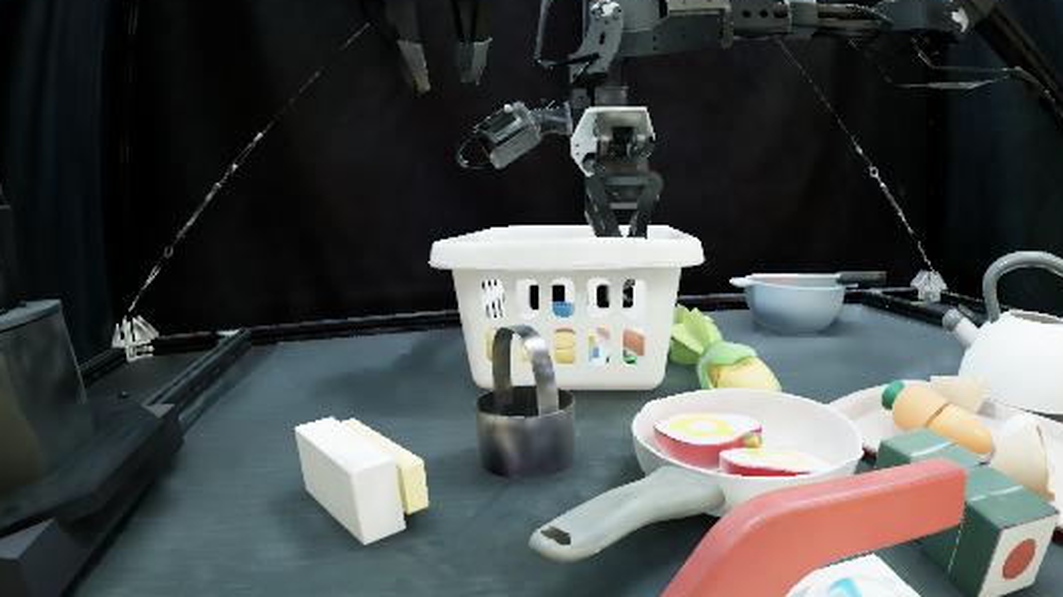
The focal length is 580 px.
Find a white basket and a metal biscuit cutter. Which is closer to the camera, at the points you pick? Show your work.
White basket: at (623, 260), depth: about 38.0 cm
Metal biscuit cutter: at (537, 443), depth: about 29.6 cm
Depths: 29.6 < 38.0
Closer: metal biscuit cutter
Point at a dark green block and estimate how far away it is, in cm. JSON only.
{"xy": [997, 565], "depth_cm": 16.6}
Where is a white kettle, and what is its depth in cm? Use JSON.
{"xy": [1059, 382], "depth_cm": 31.3}
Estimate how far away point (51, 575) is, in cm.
15.5
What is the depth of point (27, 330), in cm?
18.5
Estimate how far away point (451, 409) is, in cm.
40.6
